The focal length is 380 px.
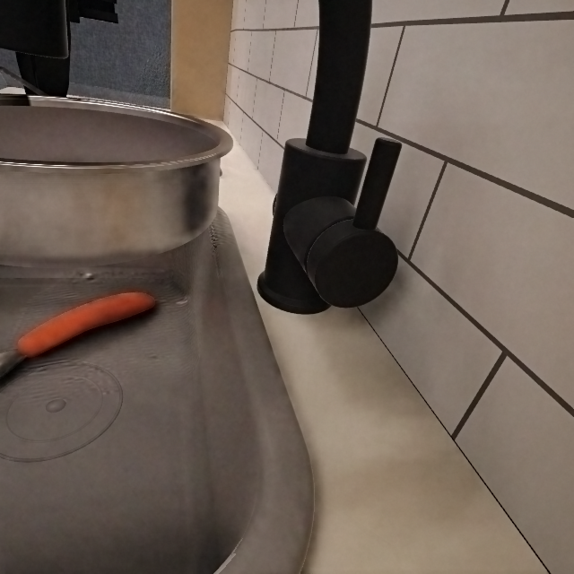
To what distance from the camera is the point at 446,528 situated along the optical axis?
0.309 ft

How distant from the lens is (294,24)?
0.850 ft

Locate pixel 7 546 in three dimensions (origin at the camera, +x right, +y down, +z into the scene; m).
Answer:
(-0.095, 0.088, 0.128)

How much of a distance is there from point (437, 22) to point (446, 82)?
2.2cm

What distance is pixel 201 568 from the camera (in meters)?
0.13

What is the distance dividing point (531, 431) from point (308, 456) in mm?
56

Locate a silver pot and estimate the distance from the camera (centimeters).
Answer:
[145,161], 9.0 centimeters

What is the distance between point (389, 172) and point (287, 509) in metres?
0.09

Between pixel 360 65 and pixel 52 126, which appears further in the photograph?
pixel 52 126

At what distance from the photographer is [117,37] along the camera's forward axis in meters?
0.62

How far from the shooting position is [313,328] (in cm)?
15.6

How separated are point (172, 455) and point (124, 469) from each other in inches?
0.78

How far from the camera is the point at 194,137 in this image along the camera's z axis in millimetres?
149

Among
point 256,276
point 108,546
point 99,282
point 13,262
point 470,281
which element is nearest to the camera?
point 13,262

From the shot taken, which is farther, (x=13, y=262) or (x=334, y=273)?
(x=334, y=273)

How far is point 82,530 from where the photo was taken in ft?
0.45

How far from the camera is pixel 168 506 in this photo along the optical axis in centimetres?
14.8

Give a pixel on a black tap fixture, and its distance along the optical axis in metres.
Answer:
[362,254], 0.118 metres

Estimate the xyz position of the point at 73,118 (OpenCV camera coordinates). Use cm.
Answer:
(-8.7, -6.8, 15.3)
